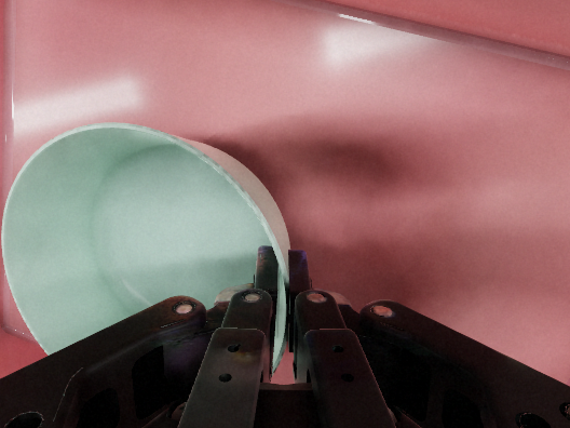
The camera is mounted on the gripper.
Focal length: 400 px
Q1. Checking: how far is pixel (55, 130) from my camera right now in mm?
A1. around 205 mm

Q2. What depth would a depth sensor at the camera report for pixel (50, 65) in mm?
A2. around 196 mm

Q3. How much is the distance from pixel (24, 144) to pixel (388, 237) in mm?
A3. around 192 mm

Q4. Compute the norm of the vector from pixel (55, 130) to pixel (50, 65). Report lengths in mm.
A4. around 31 mm

Q5. how far away is pixel (421, 150) from the camera in this shot
Report lengths in mm.
A5. around 167 mm

Q6. What distance separates pixel (388, 237) from the camera in mm?
A6. around 180 mm

